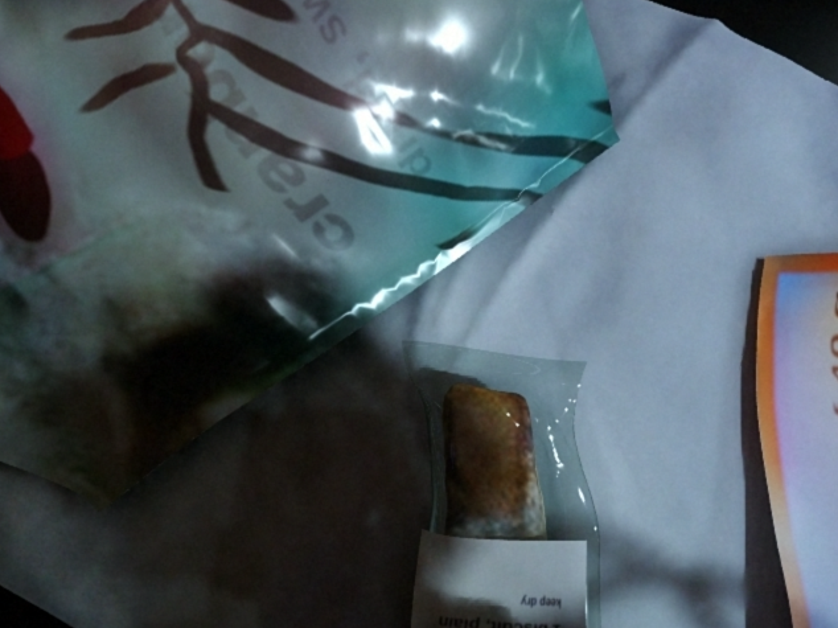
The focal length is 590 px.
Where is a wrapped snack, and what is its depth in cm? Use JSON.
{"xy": [534, 533], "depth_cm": 12.7}
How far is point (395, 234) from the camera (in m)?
0.160
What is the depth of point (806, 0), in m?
0.198
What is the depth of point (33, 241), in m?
0.150
